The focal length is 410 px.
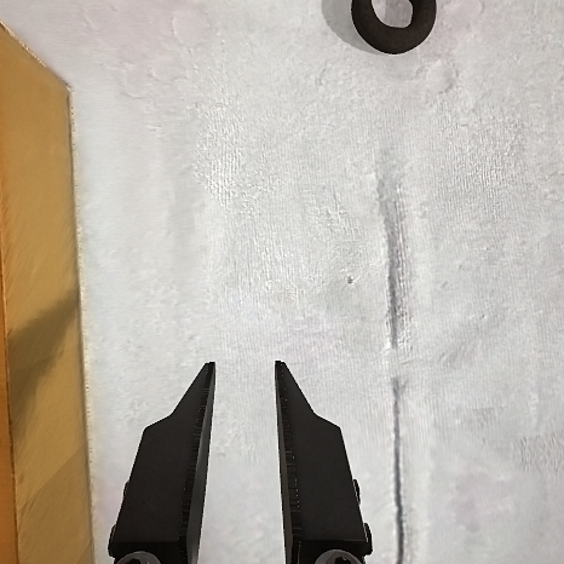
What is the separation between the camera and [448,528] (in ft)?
0.742

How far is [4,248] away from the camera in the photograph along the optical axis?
14.2 cm

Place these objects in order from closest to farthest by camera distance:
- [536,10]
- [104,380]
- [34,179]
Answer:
1. [34,179]
2. [104,380]
3. [536,10]

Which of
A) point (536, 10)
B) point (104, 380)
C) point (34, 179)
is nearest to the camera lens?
point (34, 179)

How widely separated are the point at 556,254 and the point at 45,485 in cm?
26.7

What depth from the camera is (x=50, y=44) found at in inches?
8.16

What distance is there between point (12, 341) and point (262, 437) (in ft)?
0.421

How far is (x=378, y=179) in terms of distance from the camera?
0.225 m

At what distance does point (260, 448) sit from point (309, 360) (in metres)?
0.053

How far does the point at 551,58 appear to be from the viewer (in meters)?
0.232

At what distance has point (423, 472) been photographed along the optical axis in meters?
0.222

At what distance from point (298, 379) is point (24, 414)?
0.125 meters

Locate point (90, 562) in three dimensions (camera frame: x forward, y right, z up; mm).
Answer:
(205, -97, -140)

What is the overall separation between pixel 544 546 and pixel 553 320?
0.391ft

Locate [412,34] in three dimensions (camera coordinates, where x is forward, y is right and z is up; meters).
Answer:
(0.215, 0.068, 0.131)

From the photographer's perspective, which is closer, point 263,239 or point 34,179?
point 34,179

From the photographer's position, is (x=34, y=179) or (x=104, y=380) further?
(x=104, y=380)

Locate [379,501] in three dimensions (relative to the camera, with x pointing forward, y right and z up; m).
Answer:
(0.223, 0.050, -0.114)

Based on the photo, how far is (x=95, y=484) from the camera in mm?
213

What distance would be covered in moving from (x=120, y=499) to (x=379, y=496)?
0.447 ft

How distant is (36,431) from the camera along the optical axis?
0.160 meters

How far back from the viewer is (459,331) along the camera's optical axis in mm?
219
